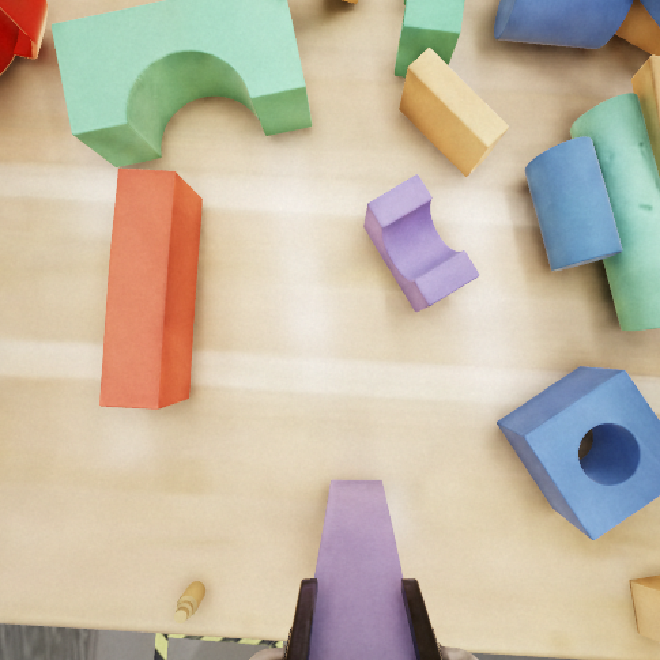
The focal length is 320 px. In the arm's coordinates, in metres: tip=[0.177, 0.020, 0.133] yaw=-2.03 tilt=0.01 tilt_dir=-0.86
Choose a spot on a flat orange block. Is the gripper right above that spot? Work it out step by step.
Flat orange block: at (462, 117)
Where the gripper would land: (354, 484)
Gap right in the image ≈ 0.070 m
Gap up in the image ≈ 0.244 m
Image right, in the arm's axes = (cos(yaw), sin(yaw)) = (cos(-2.03), sin(-2.03)) = (-0.443, -0.896)
Image up, in the arm's axes = (-sin(yaw), cos(yaw)) = (0.896, -0.443)
Move = gap right × image right + gap up × image up = 0.070 × (-0.443, -0.896) + 0.244 × (0.896, -0.443) = (0.188, -0.171) m
New position = tip + move = (0.177, 0.020) + (0.188, -0.171) = (0.365, -0.151) m
Distance to move = √(0.188² + (-0.171)²) = 0.254 m
Lined up (within 0.02 m)? 0.254 ≥ 0.02, so no
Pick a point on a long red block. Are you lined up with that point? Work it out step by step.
Long red block: at (151, 267)
Where the gripper would land: (354, 484)
Gap right in the image ≈ -0.125 m
Gap up in the image ≈ 0.149 m
Image right, in the arm's axes = (cos(yaw), sin(yaw)) = (cos(-2.03), sin(-2.03)) = (-0.443, -0.896)
Image up, in the arm's axes = (-sin(yaw), cos(yaw)) = (0.896, -0.443)
Move = gap right × image right + gap up × image up = -0.125 × (-0.443, -0.896) + 0.149 × (0.896, -0.443) = (0.189, 0.046) m
New position = tip + move = (0.177, 0.020) + (0.189, 0.046) = (0.366, 0.066) m
Distance to move = √(0.189² + 0.046²) = 0.195 m
Lined up (within 0.02 m)? 0.195 ≥ 0.02, so no
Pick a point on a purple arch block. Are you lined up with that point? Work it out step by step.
Purple arch block: at (415, 237)
Where the gripper would land: (354, 484)
Gap right in the image ≈ 0.042 m
Gap up in the image ≈ 0.174 m
Image right, in the arm's axes = (cos(yaw), sin(yaw)) = (cos(-2.03), sin(-2.03)) = (-0.443, -0.896)
Image up, in the arm's axes = (-sin(yaw), cos(yaw)) = (0.896, -0.443)
Move = gap right × image right + gap up × image up = 0.042 × (-0.443, -0.896) + 0.174 × (0.896, -0.443) = (0.137, -0.115) m
New position = tip + move = (0.177, 0.020) + (0.137, -0.115) = (0.314, -0.095) m
Distance to move = √(0.137² + (-0.115)²) = 0.179 m
Lined up (within 0.02 m)? 0.179 ≥ 0.02, so no
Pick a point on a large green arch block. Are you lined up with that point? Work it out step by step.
Large green arch block: at (108, 52)
Where the gripper would land: (354, 484)
Gap right in the image ≈ -0.155 m
Gap up in the image ≈ 0.287 m
Image right, in the arm's axes = (cos(yaw), sin(yaw)) = (cos(-2.03), sin(-2.03)) = (-0.443, -0.896)
Image up, in the arm's axes = (-sin(yaw), cos(yaw)) = (0.896, -0.443)
Move = gap right × image right + gap up × image up = -0.155 × (-0.443, -0.896) + 0.287 × (0.896, -0.443) = (0.326, 0.012) m
New position = tip + move = (0.177, 0.020) + (0.326, 0.012) = (0.503, 0.032) m
Distance to move = √(0.326² + 0.012²) = 0.326 m
Lined up (within 0.02 m)? 0.326 ≥ 0.02, so no
